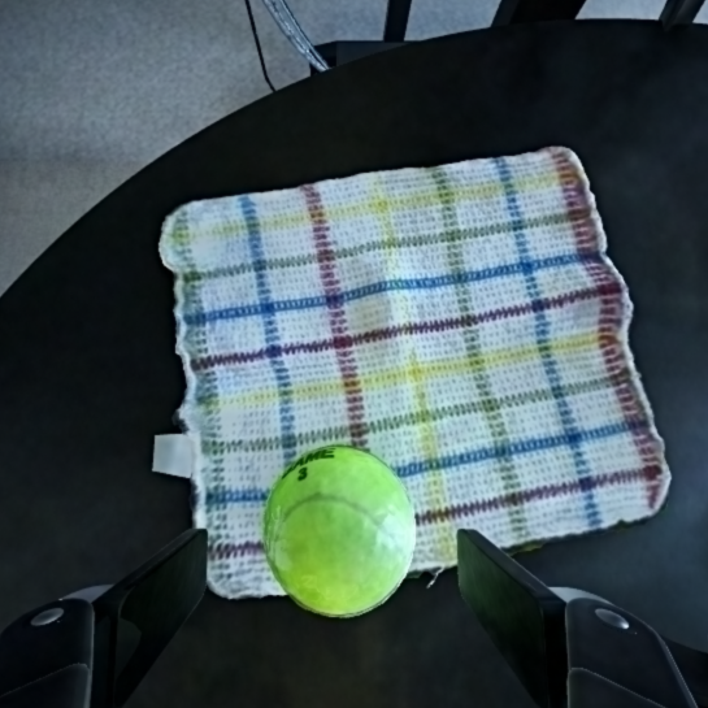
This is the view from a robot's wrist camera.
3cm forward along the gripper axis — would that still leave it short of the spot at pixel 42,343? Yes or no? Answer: yes
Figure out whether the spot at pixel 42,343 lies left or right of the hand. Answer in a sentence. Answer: In the photo, the spot at pixel 42,343 is found to the left of the gripper.
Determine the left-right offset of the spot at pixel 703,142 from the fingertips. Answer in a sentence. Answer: The side-to-side move that centers the gripper on the spot at pixel 703,142 is 26.5cm right.
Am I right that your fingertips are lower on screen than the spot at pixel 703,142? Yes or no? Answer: Yes.
